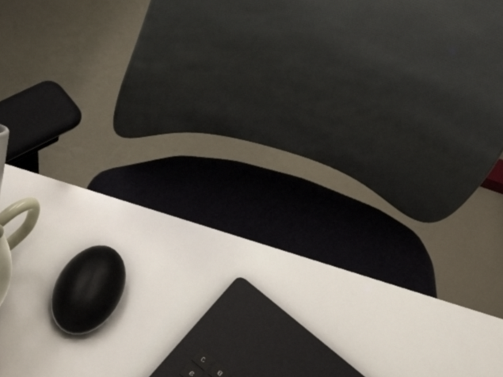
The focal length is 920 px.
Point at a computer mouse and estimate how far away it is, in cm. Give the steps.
Pixel: (101, 267)
Endpoints: (67, 332), (109, 247)
Size in pixels = sqrt((109 - 67)^2 + (332 - 247)^2) = 95 px
Actual size: about 8.9 cm
Distance from the camera = focal length * actual size / size in pixels = 920 * 8.9 / 95 = 86.2 cm
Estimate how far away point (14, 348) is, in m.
0.815
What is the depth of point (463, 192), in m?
1.185
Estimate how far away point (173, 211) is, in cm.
122.1
